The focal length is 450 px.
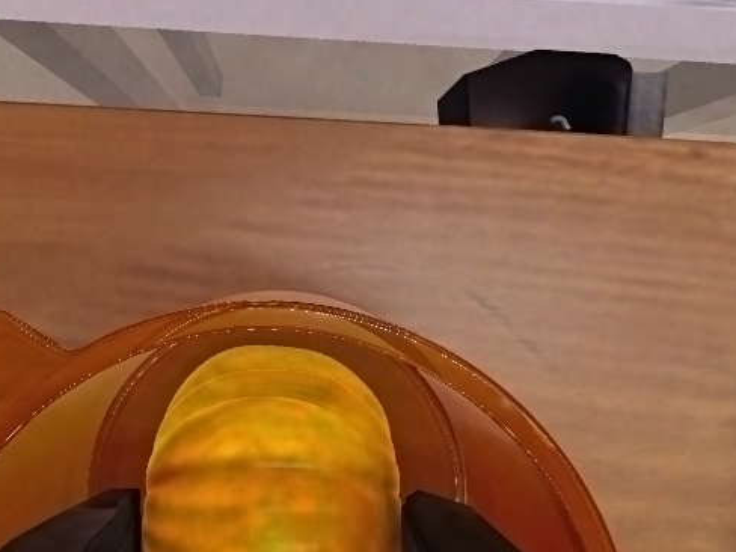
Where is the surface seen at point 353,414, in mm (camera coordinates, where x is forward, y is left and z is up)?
(79, 3, -23)

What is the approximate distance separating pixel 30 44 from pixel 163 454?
0.988 feet

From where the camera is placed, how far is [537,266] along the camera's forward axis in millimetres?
100

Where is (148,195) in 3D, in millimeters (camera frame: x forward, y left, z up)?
(85, 45, 17)

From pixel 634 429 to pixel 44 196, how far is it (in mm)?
130

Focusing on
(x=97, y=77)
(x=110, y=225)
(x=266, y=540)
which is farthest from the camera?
(x=97, y=77)

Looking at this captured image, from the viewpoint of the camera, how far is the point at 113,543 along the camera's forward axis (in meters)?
0.059

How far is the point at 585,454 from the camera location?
10.5 cm

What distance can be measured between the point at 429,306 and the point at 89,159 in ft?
0.250

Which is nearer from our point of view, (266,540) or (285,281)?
(266,540)

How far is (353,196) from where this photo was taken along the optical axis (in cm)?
9.3

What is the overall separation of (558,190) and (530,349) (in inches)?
1.31

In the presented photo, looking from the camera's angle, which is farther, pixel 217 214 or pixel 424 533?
pixel 217 214

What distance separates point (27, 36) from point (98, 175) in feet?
0.796

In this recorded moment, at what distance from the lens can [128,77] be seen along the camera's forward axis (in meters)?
0.336

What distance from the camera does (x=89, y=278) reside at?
0.085 metres

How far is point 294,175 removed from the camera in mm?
90

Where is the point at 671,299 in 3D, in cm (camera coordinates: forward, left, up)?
(10.6, -6.1, -0.4)

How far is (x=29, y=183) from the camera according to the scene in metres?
0.081

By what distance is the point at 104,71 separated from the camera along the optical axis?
29.2 centimetres

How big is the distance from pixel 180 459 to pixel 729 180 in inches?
4.68

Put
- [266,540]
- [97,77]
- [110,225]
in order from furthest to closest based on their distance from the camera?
[97,77] → [110,225] → [266,540]

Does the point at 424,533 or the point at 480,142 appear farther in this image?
the point at 480,142
